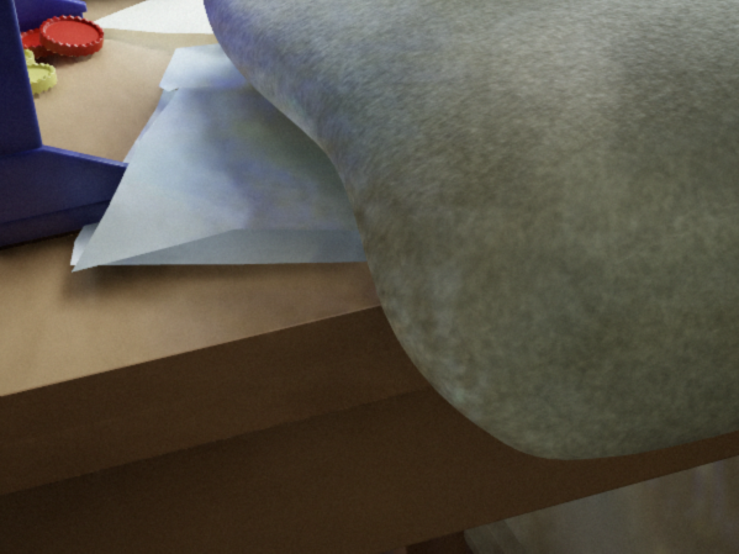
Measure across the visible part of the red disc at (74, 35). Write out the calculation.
Physical size ≈ 3.0 cm
Edges: (39, 35), (103, 35)
Size in the image = 103 − 39 = 64 px
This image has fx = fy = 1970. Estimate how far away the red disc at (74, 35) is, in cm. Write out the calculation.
Distance = focal length × physical size / size in the image = 1970 × 3.0 / 64 = 92.3 cm
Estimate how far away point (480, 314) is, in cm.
57.5
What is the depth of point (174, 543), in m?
0.697
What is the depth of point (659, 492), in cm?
137.9
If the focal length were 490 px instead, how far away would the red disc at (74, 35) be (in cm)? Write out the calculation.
Distance = focal length × physical size / size in the image = 490 × 3.0 / 64 = 23.0 cm
